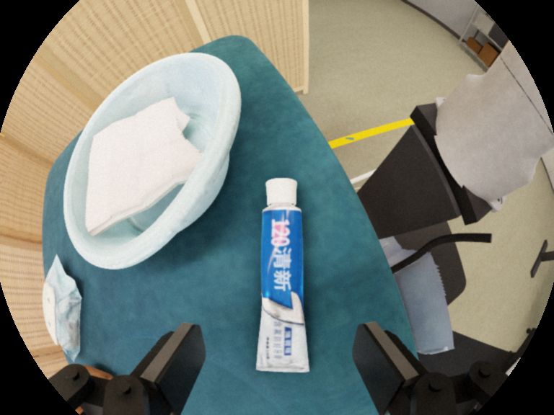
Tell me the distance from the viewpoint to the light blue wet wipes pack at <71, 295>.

18.1 centimetres.

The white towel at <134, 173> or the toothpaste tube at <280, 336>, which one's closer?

The toothpaste tube.

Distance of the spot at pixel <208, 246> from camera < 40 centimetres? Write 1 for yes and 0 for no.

1

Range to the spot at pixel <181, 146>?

19.4 centimetres.

